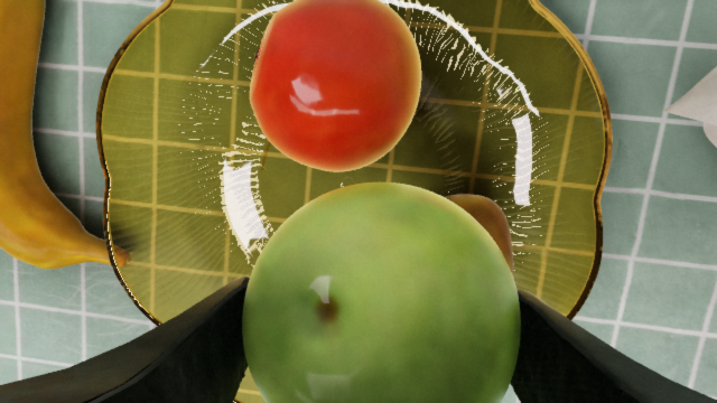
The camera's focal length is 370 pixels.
how far away is the spot at x=53, y=13 from the red fruit near x=315, y=102
Give it in mm. Leave out the unit.
=> 197
Under 200 mm from the camera, the spot at x=171, y=334? Write 1 for yes and 0 for no.
=> 1
Tell me the distance from the viewpoint to the red fruit near x=315, y=102. Give it in mm. Leave out the unit.
=> 131
What's the depth to the spot at x=280, y=133, in mm? Leave out the unit.
=> 145
